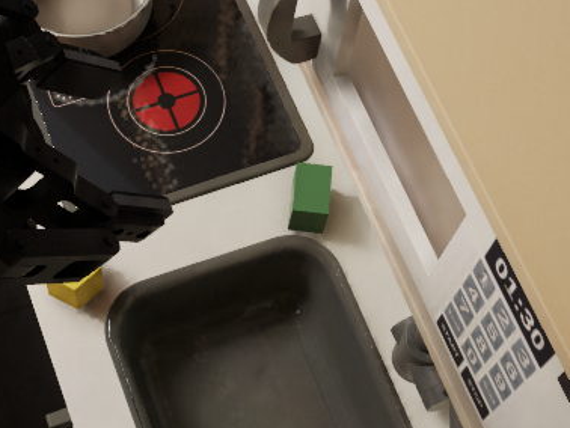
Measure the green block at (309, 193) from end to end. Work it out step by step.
Physical span ≈ 5.1 cm
Edges: (306, 231), (313, 164)
Apparent span = √((313 − 306)² + (231 − 164)²) = 67 px
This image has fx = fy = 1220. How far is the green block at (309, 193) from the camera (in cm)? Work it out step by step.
Depth = focal length × physical span ÷ apparent span = 1220 × 5.1 ÷ 67 = 92.9 cm
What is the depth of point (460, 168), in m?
0.51
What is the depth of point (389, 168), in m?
0.61
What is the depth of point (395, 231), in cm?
61.1
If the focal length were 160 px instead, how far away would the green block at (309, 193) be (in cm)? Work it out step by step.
Depth = focal length × physical span ÷ apparent span = 160 × 5.1 ÷ 67 = 12.2 cm
